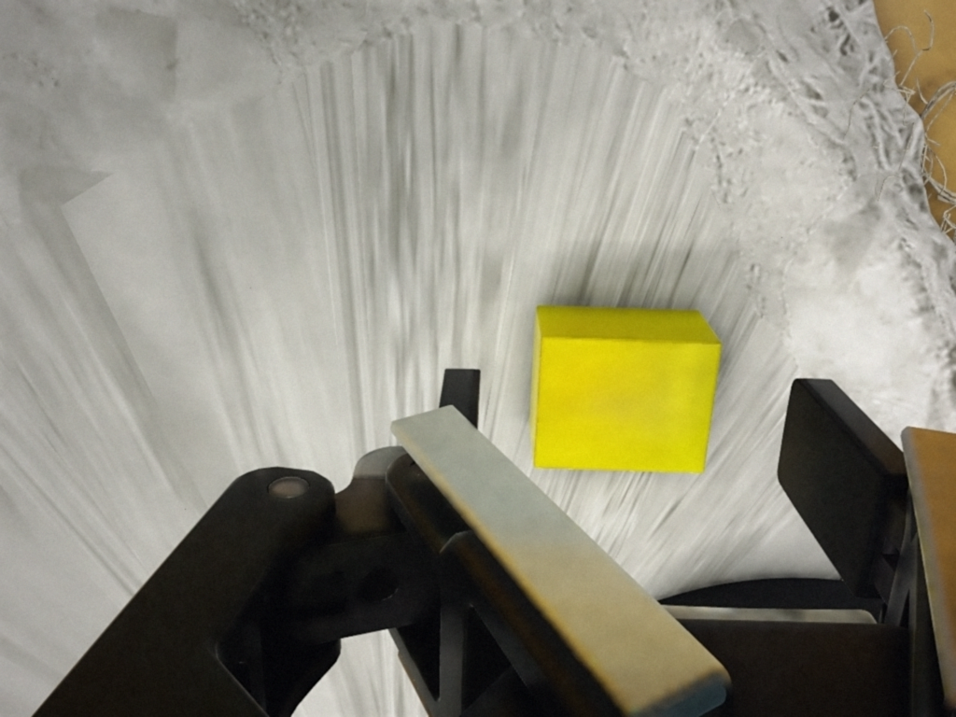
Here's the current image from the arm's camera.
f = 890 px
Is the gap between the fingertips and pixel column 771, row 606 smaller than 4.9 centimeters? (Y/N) N
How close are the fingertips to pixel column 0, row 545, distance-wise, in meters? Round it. 0.16 meters
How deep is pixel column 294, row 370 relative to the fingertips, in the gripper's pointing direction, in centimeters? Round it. 3 centimeters
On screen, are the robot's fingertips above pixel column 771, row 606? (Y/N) Y
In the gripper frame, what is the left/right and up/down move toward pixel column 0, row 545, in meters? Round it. 0.15 meters to the left; 0.05 meters down
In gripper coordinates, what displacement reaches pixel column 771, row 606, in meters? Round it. 0.04 meters to the right; 0.06 meters down; 0.02 meters forward
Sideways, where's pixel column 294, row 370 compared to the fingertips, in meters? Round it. 0.07 meters to the left
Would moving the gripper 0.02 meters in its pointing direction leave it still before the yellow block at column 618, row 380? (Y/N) N
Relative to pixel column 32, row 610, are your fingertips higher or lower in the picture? higher
